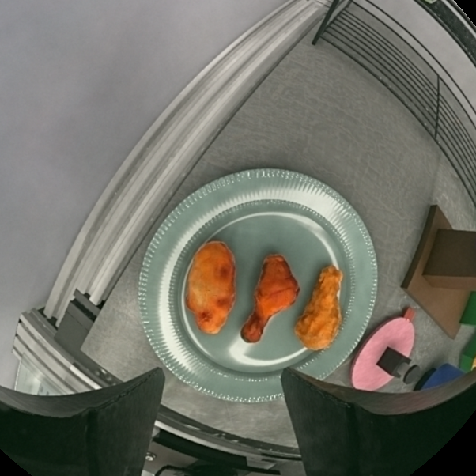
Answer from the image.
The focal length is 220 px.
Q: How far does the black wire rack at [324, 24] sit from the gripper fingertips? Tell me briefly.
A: Something like 33.6 cm.
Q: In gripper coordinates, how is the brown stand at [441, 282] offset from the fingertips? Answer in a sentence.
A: It's 25.7 cm right, 1.6 cm down and 6.1 cm forward.
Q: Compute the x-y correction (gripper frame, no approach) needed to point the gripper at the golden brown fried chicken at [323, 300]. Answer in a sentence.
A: In gripper coordinates, pointing the fingers straight at the golden brown fried chicken at [323, 300] calls for a shift of 8.7 cm right and 1.3 cm down.
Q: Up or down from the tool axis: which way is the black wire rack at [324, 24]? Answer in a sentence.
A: Go up.
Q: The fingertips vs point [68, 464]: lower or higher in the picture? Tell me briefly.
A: The fingertips are higher in the picture.
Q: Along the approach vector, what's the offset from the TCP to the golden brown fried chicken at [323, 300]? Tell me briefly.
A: Still 7.0 cm.
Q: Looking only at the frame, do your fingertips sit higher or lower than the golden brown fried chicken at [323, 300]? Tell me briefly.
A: The fingertips are lower in the frame.
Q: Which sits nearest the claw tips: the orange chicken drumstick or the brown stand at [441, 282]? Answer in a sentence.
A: Pretty sure it's the orange chicken drumstick.
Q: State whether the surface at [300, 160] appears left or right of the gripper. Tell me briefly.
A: Right, judging by the image.
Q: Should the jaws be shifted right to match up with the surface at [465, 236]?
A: yep
